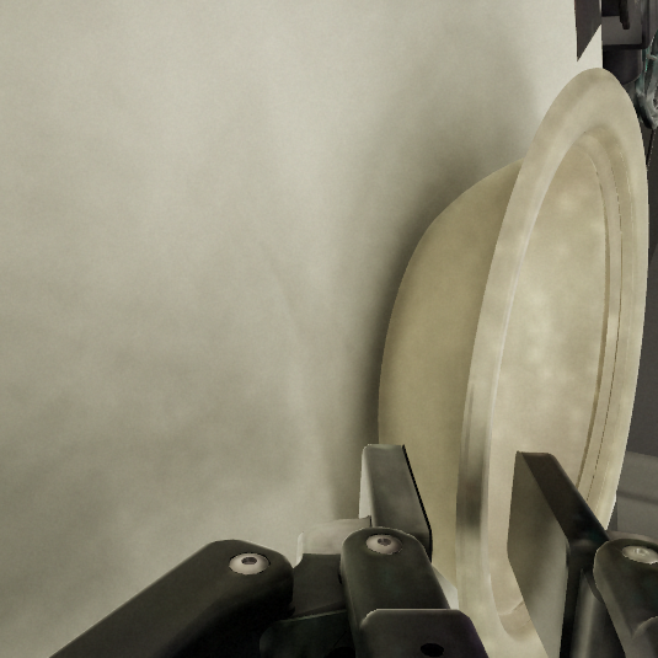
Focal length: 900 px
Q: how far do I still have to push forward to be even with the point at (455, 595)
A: approx. 10.0 cm
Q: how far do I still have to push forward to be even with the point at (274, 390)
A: approx. 1.1 cm
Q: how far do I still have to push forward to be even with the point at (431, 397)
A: approx. 2.8 cm
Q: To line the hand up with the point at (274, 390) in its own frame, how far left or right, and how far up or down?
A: left by 3.4 cm; up by 1.7 cm
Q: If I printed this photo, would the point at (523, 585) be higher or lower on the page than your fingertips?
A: lower
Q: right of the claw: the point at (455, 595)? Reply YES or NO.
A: YES
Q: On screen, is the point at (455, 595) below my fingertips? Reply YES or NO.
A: YES
